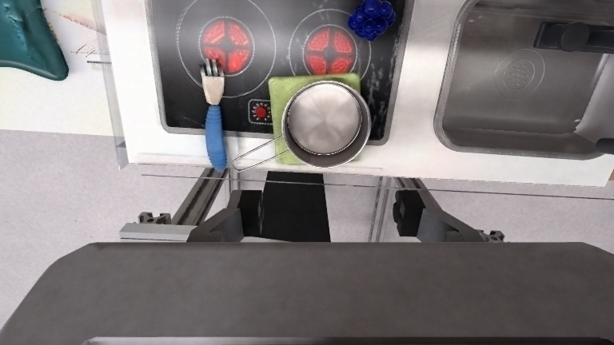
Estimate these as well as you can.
**Of the surface at (506, 41) and the surface at (242, 303), which lies nearer to the camera?**
The surface at (242, 303).

**Check which of the fork at (214, 122) and the surface at (486, 331) is farther from the camera.**
The fork at (214, 122).

**What is the distance between the camera and the surface at (530, 302)?**
About 99mm.

**I'd like the distance from the camera to the silver pot at (334, 137).**
About 405mm.

**which one closer to camera, the surface at (417, 0) or the surface at (506, 176)?**
The surface at (417, 0).

**The fork at (214, 122) from the silver pot at (334, 137), distance?**
About 144mm.

**Depth reading at the surface at (569, 255)?**
About 114mm.

